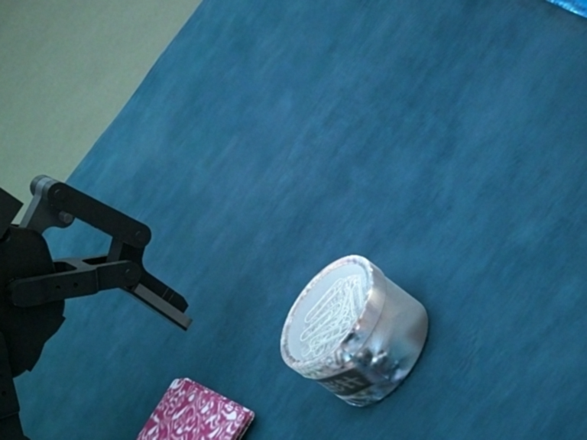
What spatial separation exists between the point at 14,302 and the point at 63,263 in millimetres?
47

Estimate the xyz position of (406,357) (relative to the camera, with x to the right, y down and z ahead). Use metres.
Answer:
(0.052, 0.063, 1.085)

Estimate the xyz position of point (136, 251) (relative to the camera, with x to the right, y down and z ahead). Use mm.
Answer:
(-76, 15, 1154)

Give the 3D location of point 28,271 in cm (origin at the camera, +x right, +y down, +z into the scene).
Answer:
(-12.6, 2.5, 112.6)

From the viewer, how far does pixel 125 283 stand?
114.9 cm

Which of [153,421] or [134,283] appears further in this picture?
[153,421]

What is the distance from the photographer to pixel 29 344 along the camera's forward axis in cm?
113.3

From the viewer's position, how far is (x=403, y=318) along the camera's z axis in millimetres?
1086

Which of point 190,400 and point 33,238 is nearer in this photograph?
point 33,238

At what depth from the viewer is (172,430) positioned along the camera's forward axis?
3.974 ft

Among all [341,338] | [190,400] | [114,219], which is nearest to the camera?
[341,338]

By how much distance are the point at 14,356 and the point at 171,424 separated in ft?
0.385

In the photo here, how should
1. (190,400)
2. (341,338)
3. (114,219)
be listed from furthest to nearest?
(190,400) → (114,219) → (341,338)

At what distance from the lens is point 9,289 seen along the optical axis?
111.9 centimetres

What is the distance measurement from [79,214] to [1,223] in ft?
0.298

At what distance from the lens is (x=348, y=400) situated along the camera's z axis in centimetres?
110.2

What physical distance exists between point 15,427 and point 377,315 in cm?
19.0

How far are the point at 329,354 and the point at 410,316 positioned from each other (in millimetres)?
44

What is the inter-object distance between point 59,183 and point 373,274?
0.159 metres

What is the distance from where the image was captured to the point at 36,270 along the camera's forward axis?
3.700ft

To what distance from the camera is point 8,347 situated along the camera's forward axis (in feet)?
3.701

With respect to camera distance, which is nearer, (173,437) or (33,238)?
(33,238)

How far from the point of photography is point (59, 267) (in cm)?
115.7
